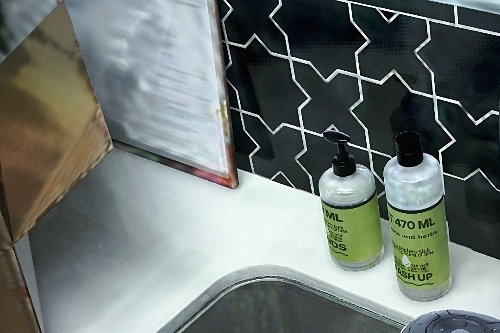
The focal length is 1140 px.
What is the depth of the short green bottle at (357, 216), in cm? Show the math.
Real size: about 6.7 cm
Opposite edges: (324, 221), (379, 213)
Size in pixels = sqrt((379 - 324)^2 + (221 - 213)^2) = 56 px
Depth = focal length * real size / size in pixels = 1140 * 6.7 / 56 = 136.4 cm
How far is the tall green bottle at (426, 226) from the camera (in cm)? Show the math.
Real size: about 6.3 cm
Opposite edges: (390, 230), (446, 224)
Size in pixels = sqrt((446 - 390)^2 + (230 - 224)^2) = 56 px
Depth = focal length * real size / size in pixels = 1140 * 6.3 / 56 = 128.2 cm
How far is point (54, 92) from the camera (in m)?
1.400
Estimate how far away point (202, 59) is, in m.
1.496
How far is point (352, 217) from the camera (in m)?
1.342
